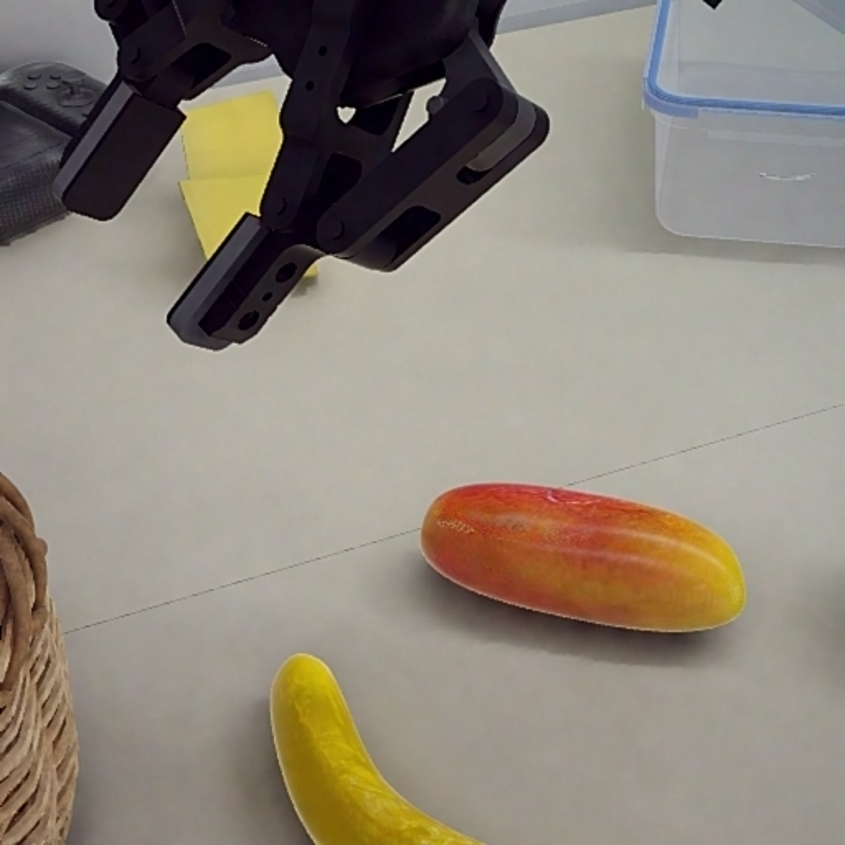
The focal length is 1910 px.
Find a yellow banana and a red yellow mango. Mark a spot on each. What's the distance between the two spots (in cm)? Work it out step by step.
Yellow banana: at (337, 776), depth ~ 58.5 cm
Red yellow mango: at (517, 535), depth ~ 66.7 cm
Gap across the image ~ 9.1 cm
Depth gap = 66.7 - 58.5 = 8.2 cm
Straight-line distance = sqrt(gap across the image**2 + depth gap**2) = sqrt(9.1**2 + 8.2**2) = 12.2 cm
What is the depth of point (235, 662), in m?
0.675
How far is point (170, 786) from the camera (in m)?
0.628
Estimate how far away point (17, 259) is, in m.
0.895
